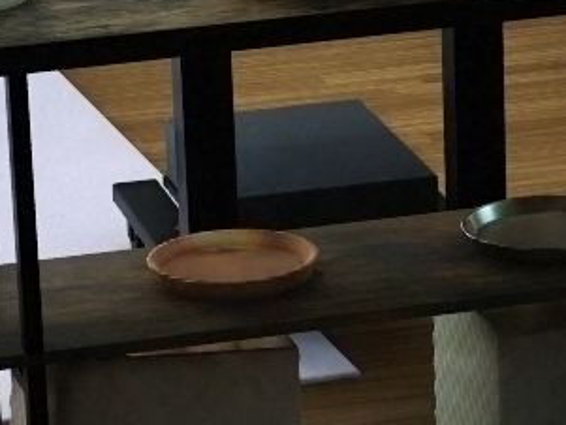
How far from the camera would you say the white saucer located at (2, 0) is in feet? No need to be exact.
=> Approx. 13 feet
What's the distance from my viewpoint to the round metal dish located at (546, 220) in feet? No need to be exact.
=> Approx. 14 feet
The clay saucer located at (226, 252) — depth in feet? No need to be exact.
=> Approx. 14 feet
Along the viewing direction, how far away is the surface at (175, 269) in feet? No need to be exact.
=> Approx. 14 feet
